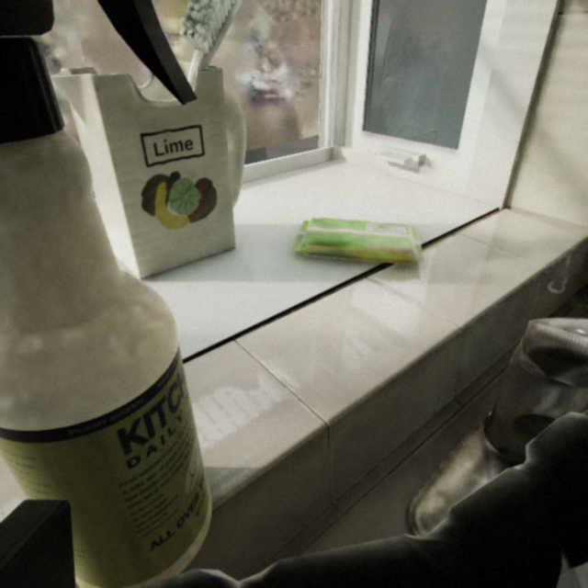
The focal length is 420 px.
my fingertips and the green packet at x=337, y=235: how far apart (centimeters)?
About 38.4 cm.
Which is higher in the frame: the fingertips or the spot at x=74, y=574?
The fingertips.
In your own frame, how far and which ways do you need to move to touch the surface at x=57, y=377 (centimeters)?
Left 7.5 cm; up 1.1 cm; forward 3.8 cm.
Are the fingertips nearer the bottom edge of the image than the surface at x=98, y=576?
No.
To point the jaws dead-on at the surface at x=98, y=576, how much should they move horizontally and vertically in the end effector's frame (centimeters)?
Left 8.7 cm; down 8.5 cm.
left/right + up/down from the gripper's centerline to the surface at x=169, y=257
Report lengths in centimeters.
Left 13.1 cm; up 3.2 cm.
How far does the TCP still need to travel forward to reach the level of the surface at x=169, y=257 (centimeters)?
About 33.6 cm.
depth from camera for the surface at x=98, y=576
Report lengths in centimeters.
About 16.7 cm.
